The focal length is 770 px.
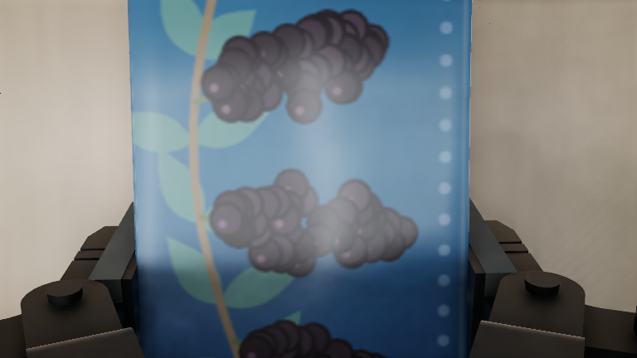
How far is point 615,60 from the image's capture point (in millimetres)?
180

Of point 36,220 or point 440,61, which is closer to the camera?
point 440,61

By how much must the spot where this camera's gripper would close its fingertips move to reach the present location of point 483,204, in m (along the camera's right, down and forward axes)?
(0.043, -0.008, 0.030)

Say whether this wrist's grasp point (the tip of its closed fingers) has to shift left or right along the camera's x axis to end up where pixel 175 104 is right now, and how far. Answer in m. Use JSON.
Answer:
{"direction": "left", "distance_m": 0.019}

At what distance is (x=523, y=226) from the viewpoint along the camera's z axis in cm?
18.3

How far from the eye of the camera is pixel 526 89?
7.09 inches

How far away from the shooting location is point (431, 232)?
122 mm

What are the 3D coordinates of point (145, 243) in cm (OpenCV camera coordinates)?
(-2.7, 1.0, 12.1)

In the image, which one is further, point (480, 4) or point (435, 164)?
point (480, 4)

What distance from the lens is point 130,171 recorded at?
18.0 cm

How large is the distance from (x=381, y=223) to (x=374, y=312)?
0.015 meters

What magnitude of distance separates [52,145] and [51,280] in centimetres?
3.2

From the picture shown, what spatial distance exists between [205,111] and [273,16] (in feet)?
0.059

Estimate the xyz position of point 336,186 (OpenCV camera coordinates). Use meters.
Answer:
(0.003, 0.001, 0.120)

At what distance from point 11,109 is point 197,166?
8.0 cm

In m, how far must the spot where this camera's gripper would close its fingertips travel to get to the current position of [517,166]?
0.061

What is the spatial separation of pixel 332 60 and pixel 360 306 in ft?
0.129

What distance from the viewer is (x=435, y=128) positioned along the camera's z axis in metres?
0.120

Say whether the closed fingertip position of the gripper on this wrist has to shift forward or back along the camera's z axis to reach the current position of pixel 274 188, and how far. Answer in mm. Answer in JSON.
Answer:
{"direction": "back", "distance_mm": 32}

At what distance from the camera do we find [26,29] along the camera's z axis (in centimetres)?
17.6

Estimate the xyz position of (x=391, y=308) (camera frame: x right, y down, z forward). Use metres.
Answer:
(0.012, 0.021, 0.123)

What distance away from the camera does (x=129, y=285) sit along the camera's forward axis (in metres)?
0.117

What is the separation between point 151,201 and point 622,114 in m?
0.117

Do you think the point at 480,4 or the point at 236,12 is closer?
the point at 236,12

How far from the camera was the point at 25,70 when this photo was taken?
6.96 inches
